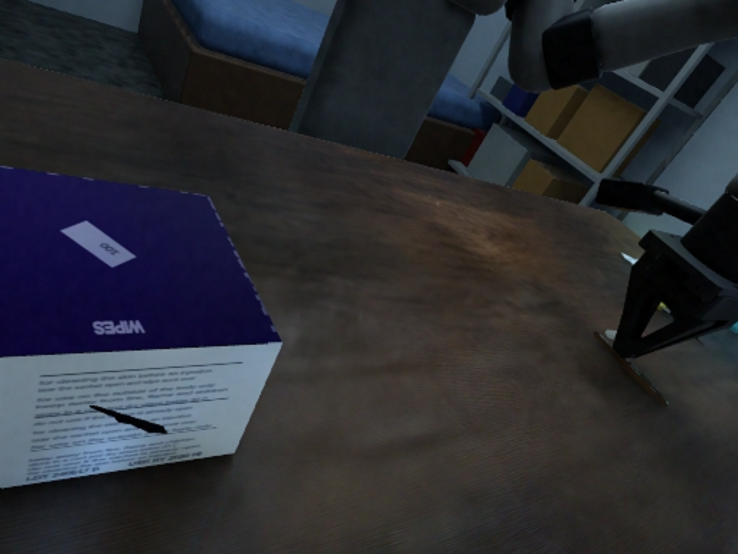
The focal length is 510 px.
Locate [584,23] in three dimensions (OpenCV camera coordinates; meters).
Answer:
(0.265, -0.311, 0.622)

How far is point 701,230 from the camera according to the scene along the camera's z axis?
364mm

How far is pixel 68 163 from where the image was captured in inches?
12.83

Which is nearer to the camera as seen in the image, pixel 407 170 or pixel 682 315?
pixel 682 315

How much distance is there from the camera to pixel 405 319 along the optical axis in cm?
35.4

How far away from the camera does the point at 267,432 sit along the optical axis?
23.3 centimetres

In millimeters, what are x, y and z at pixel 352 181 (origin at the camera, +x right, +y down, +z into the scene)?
(-17, -96, 505)

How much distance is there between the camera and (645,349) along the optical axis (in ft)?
1.325

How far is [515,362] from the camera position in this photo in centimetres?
37.2

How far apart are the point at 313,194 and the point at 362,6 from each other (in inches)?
12.55

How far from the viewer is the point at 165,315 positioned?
0.560ft

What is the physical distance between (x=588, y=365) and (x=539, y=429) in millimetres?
122

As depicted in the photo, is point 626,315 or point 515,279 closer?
point 626,315

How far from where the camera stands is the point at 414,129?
2.431 feet

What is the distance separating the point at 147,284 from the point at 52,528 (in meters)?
0.086

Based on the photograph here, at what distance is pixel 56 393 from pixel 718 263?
395mm

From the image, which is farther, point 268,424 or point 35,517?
point 268,424
